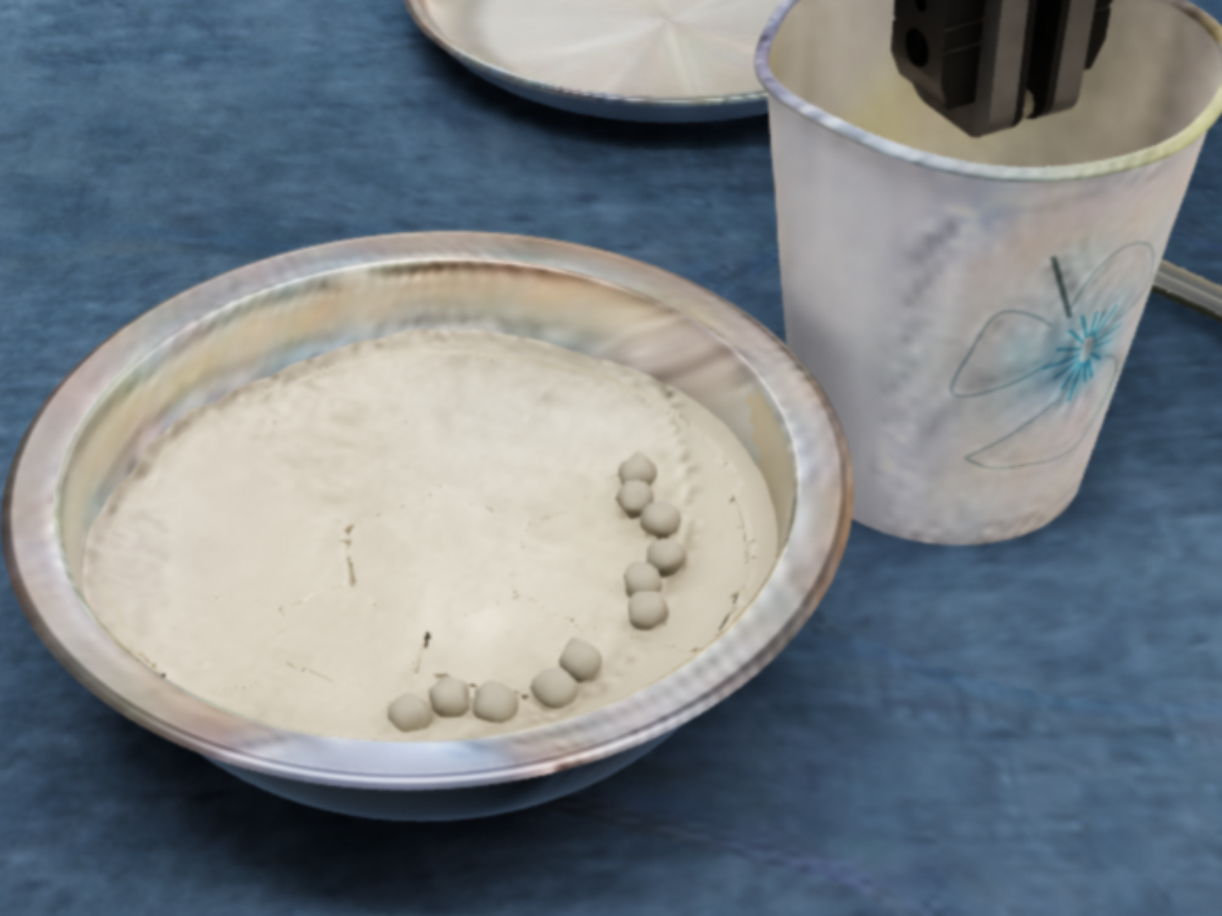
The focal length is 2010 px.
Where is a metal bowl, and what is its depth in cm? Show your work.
Pixel: (94, 472)
Edges: (1, 525), (850, 525)
Apparent size = 850 - 1 = 849 px
True size: about 13.2 cm
Depth = focal length * true size / apparent size = 2010 * 13.2 / 849 = 31.3 cm
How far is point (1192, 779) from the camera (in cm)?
31.4
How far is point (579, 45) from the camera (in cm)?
51.9
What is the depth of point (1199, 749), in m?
0.319
